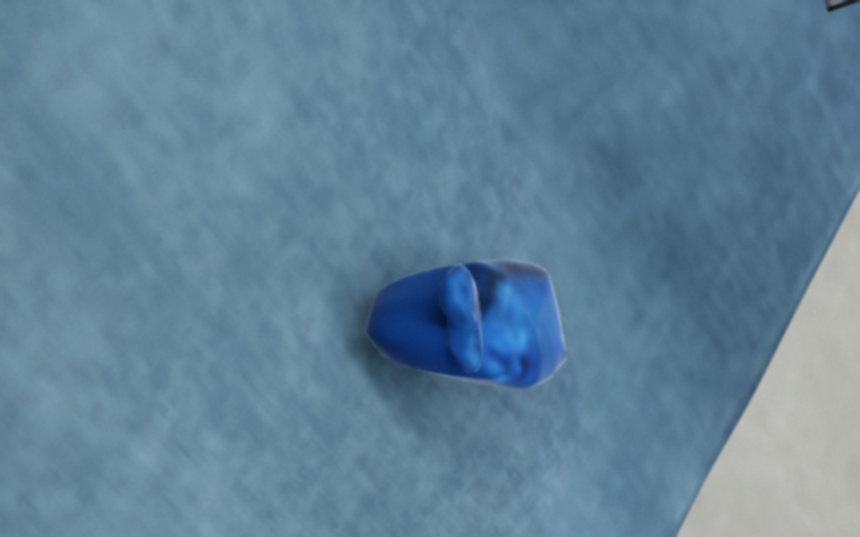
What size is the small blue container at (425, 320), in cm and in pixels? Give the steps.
Actual size ≈ 7.6 cm
Edge pixels: (367, 324), (561, 324)
Apparent size = 561 − 367 = 194 px
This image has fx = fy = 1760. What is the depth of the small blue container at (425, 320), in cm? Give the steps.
Depth = focal length × actual size ÷ apparent size = 1760 × 7.6 ÷ 194 = 68.9 cm
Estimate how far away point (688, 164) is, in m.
0.86
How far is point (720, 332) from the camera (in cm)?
85.8
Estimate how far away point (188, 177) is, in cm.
65.6
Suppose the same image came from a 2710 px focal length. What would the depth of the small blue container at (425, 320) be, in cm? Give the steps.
Depth = focal length × actual size ÷ apparent size = 2710 × 7.6 ÷ 194 = 106.2 cm
